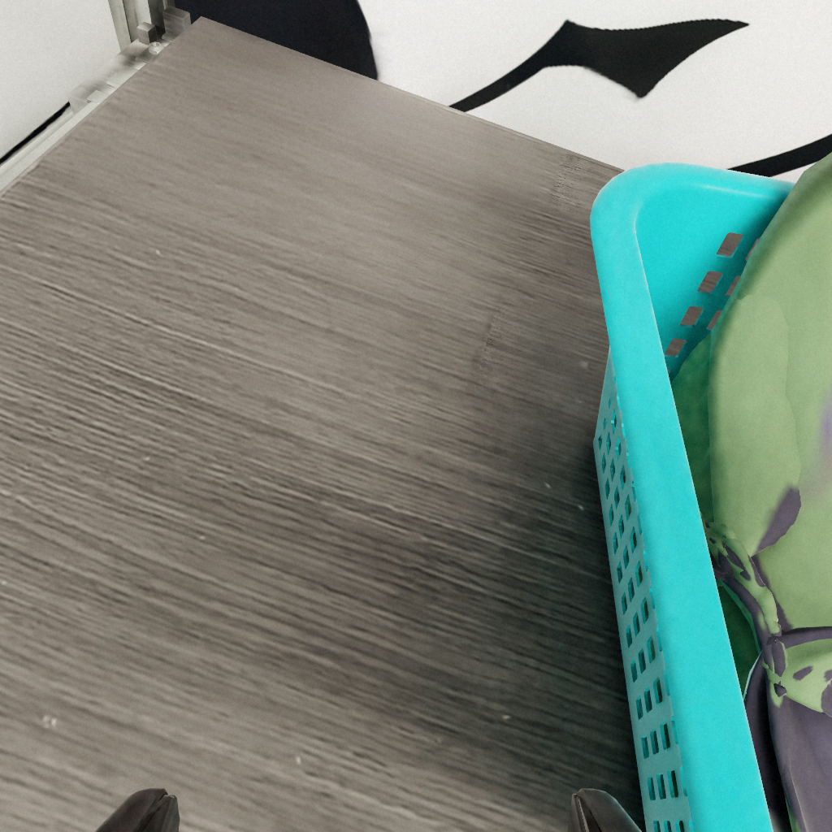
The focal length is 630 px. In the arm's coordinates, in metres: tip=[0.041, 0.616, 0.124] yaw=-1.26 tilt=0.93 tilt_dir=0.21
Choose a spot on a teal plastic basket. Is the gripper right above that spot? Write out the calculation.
Teal plastic basket: pixel (669, 201)
Going straight down, the gripper lands at: (329, 822)
Offset right in the picture ≈ 0.088 m
Offset up in the picture ≈ 0.162 m
Picture right, in the arm's axes = (cos(yaw), sin(yaw)) = (cos(-1.26), sin(-1.26)) = (0.306, -0.952)
Picture up, in the arm's axes = (-sin(yaw), cos(yaw)) = (0.952, 0.306)
Move = offset right × picture right + offset up × picture up = 0.088 × (0.306, -0.952) + 0.162 × (0.952, 0.306) = (0.181, -0.034) m
New position = tip + move = (0.041, 0.616) + (0.181, -0.034) = (0.222, 0.582) m
Distance to move = √(0.181² + (-0.034)²) = 0.184 m
Lined up (within 0.02 m)? 0.184 ≥ 0.02, so no
